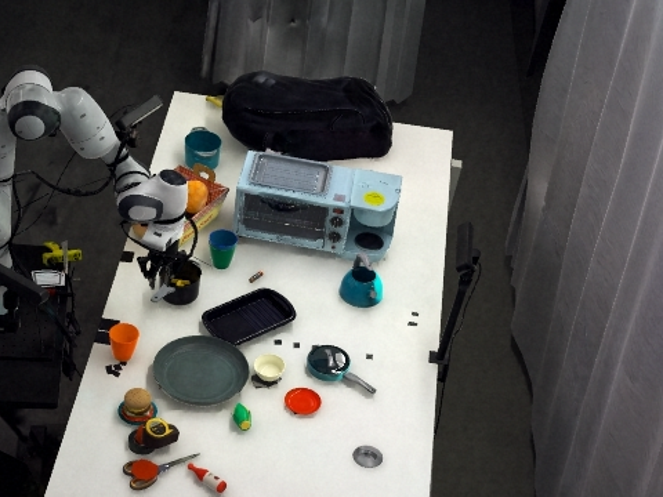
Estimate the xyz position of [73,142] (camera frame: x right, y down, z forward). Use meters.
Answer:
(-0.620, -0.254, 3.738)

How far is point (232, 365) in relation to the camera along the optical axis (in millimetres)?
4080

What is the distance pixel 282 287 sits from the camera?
14.295ft

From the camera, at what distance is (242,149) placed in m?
4.84

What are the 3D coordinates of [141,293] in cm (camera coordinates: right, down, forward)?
(-52.2, 12.3, 427.5)

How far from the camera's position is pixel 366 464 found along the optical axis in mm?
3864

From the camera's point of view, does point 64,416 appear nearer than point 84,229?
Yes

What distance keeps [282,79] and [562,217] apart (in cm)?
97.3

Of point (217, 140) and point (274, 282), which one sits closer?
point (274, 282)

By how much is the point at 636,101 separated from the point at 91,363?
62.04 inches

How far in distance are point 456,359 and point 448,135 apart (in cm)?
80.8

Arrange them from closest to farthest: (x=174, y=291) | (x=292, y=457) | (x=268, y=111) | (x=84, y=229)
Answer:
(x=292, y=457)
(x=174, y=291)
(x=268, y=111)
(x=84, y=229)

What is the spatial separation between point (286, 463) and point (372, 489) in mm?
221

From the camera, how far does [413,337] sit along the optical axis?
4256 mm

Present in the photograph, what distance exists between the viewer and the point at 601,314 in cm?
424.2

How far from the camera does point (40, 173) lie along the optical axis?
5.89 m

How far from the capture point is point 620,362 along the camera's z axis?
12.388 ft
